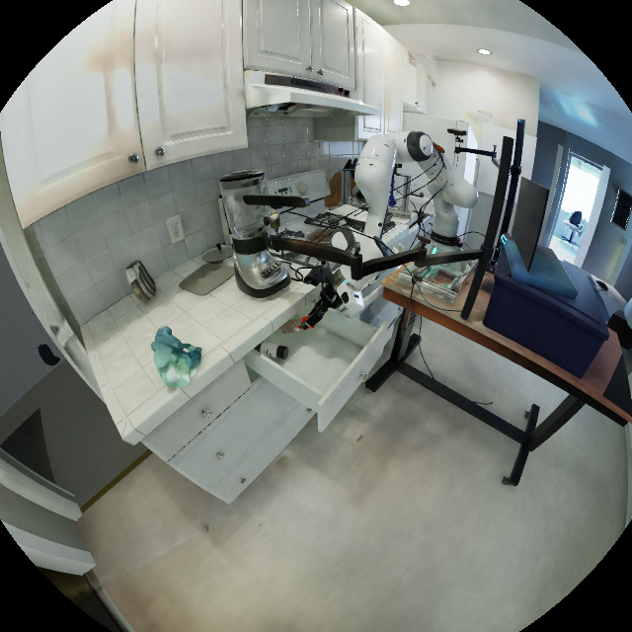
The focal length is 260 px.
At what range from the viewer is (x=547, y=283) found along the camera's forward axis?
1.921 ft

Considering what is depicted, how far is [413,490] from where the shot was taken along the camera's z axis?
1.062 metres

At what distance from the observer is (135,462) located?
3.700 feet

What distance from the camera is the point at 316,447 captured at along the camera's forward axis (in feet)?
4.259

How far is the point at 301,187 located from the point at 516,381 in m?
2.026

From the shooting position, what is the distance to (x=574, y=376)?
0.556 m

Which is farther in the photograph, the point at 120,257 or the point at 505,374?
the point at 505,374

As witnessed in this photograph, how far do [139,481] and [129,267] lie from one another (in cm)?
123.1

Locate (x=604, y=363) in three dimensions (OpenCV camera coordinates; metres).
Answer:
(1.174, 0.195, 0.561)

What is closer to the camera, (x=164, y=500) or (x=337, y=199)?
(x=164, y=500)

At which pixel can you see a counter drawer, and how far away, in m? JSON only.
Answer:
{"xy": [282, 428], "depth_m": 1.088}

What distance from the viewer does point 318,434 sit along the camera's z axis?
1365 millimetres

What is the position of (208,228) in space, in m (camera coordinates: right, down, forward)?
(-0.501, -0.409, 1.094)

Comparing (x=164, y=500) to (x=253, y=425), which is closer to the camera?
(x=253, y=425)

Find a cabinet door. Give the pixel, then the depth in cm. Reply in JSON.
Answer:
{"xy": [198, 112], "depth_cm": 55.1}

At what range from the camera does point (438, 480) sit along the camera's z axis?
1082 millimetres

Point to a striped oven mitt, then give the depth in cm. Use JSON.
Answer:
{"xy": [133, 272], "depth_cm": 75.5}

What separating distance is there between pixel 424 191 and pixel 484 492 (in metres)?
2.157

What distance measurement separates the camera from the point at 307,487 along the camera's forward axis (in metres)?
1.119

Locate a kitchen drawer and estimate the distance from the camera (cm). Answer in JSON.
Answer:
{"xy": [229, 431], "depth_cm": 76.7}

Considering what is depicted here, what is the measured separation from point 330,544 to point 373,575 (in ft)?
0.875
